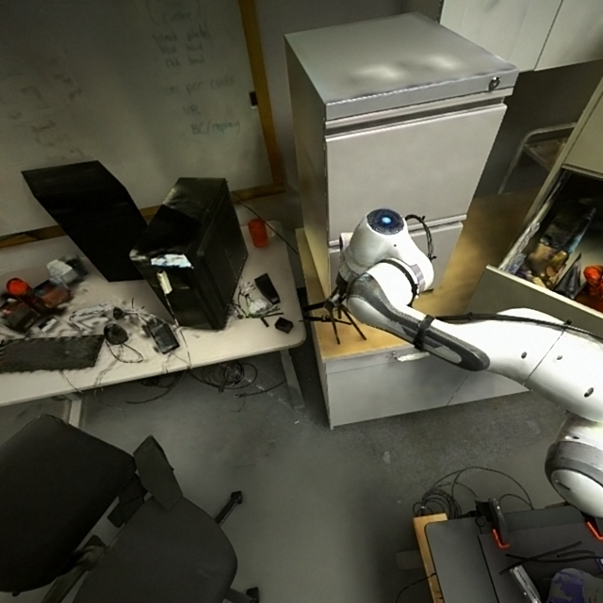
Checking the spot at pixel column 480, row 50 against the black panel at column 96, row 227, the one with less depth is the spot at pixel column 480, row 50.
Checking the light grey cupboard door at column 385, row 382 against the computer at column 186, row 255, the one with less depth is the computer.
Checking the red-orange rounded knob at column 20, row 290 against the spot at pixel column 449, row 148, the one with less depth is the spot at pixel column 449, row 148.
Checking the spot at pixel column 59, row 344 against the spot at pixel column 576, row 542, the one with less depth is the spot at pixel column 576, row 542.
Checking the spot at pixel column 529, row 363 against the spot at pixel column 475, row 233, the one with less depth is the spot at pixel column 529, row 363.
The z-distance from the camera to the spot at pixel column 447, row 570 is 0.839 m.
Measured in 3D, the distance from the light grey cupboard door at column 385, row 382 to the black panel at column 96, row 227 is 1.323 m.
